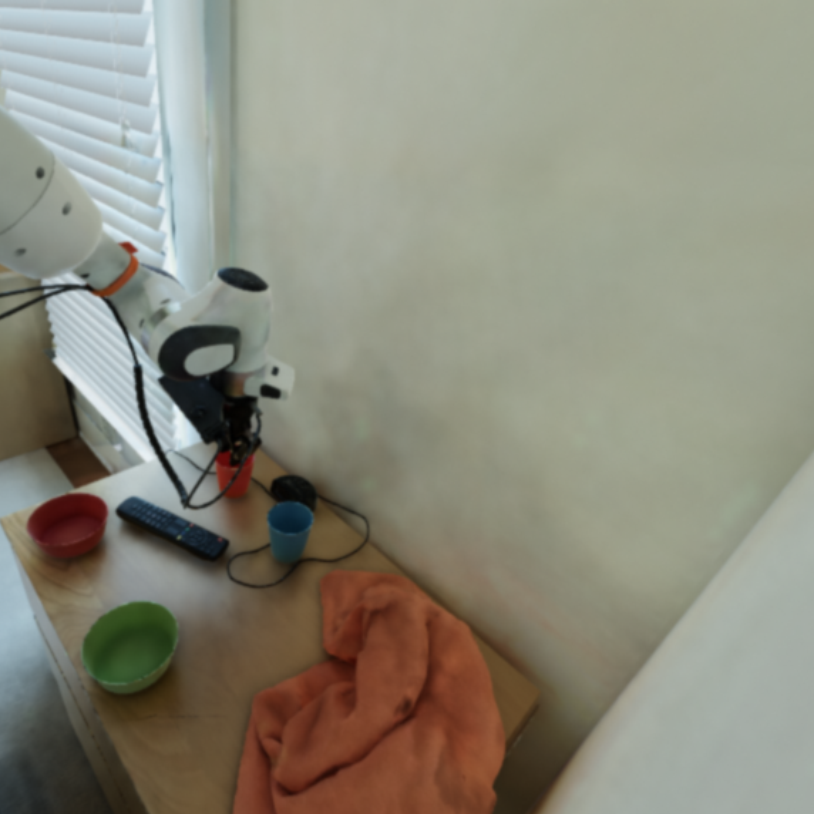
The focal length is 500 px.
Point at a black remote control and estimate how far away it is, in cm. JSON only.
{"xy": [143, 510], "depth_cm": 88.3}
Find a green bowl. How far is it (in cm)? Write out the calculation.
Pixel: (127, 641)
Edges: (102, 615), (162, 675)
Size in the image = √((162 - 102)² + (675 - 615)²) = 85 px
Real size ≈ 12.0 cm
Distance from the camera = focal length × real size / size in the image = 500 × 12.0 / 85 = 70.6 cm
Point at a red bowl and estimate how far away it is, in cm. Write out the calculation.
Pixel: (59, 538)
Edges: (27, 525), (106, 525)
Size in the image = 106 - 27 = 79 px
Real size ≈ 12.6 cm
Distance from the camera = focal length × real size / size in the image = 500 × 12.6 / 79 = 79.7 cm
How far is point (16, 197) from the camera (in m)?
0.40
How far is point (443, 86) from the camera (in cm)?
58.6
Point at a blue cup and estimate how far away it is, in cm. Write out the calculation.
Pixel: (282, 517)
Edges: (290, 502), (290, 563)
Size in the image = 563 - 502 = 61 px
Real size ≈ 10.2 cm
Distance from the camera = focal length × real size / size in the image = 500 × 10.2 / 61 = 83.6 cm
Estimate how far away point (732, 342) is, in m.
0.47
